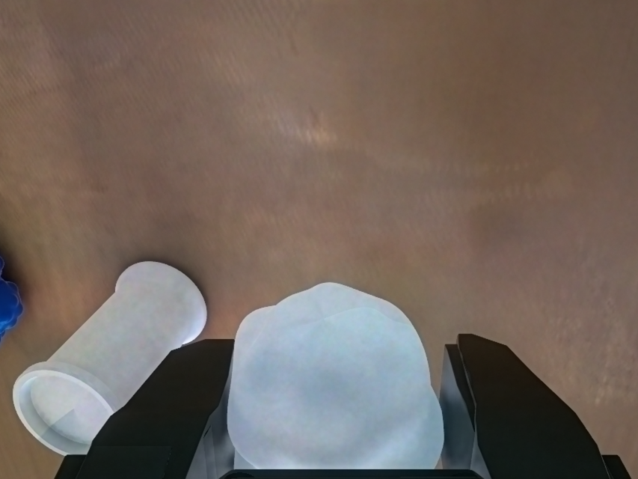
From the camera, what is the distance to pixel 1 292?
0.195 meters

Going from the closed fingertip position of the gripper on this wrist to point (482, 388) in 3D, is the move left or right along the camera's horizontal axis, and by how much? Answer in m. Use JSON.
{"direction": "right", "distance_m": 0.023}

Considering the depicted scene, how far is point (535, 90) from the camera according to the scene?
138 millimetres

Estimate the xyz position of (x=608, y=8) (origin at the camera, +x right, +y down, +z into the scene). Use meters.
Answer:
(0.058, -0.047, 0.128)

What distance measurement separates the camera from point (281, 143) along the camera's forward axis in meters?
0.159

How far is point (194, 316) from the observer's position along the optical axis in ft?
0.609

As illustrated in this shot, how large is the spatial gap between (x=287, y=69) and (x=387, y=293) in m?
0.064

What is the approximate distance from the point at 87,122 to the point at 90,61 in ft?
0.055

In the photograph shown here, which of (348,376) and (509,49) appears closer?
(348,376)

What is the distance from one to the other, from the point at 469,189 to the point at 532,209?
0.016 meters

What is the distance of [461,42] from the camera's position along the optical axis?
137 mm

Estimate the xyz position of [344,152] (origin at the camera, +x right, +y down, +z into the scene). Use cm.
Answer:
(0.6, -2.1, 15.6)

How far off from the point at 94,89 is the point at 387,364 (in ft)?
0.361

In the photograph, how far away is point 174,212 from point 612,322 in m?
0.119

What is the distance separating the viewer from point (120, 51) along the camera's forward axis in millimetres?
158

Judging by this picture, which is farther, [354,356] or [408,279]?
[408,279]

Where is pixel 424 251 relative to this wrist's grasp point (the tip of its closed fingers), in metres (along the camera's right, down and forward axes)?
(0.023, -0.023, 0.031)

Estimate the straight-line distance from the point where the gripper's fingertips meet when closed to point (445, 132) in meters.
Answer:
0.059

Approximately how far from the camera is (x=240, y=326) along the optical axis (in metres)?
0.117

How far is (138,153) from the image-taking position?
0.561ft

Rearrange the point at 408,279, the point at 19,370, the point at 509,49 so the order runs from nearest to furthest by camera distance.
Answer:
the point at 509,49, the point at 408,279, the point at 19,370

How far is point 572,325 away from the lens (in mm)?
163

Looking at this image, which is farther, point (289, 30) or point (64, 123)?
point (64, 123)

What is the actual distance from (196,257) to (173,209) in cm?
1.5

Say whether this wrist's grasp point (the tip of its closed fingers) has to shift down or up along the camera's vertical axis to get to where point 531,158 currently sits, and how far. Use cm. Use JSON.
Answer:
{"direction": "up", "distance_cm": 4.5}

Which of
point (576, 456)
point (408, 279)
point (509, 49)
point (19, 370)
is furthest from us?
point (19, 370)

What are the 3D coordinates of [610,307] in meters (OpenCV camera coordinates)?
(0.073, 0.017, 0.158)
